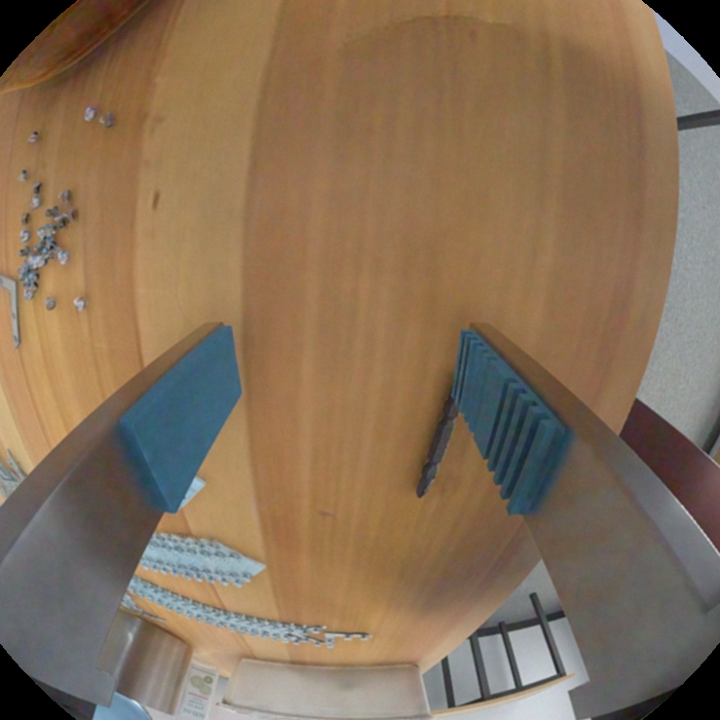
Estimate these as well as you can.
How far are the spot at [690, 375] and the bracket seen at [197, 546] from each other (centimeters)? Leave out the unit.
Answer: 189
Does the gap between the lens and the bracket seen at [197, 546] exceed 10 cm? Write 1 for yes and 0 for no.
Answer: 1
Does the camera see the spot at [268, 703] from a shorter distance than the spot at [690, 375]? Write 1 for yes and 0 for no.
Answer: 1
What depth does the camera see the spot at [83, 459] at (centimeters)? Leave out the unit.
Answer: 3
